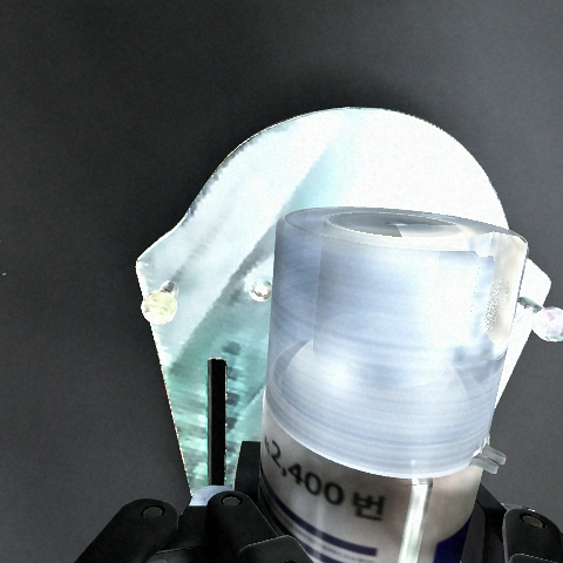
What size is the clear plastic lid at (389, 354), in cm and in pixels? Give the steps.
Real size: about 6.6 cm
Opposite edges: (376, 474), (405, 210)
Size in the image = sqrt((405 - 376)^2 + (474 - 210)^2) = 266 px
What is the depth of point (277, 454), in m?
0.111
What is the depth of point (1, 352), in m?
0.233
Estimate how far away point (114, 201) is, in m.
0.206
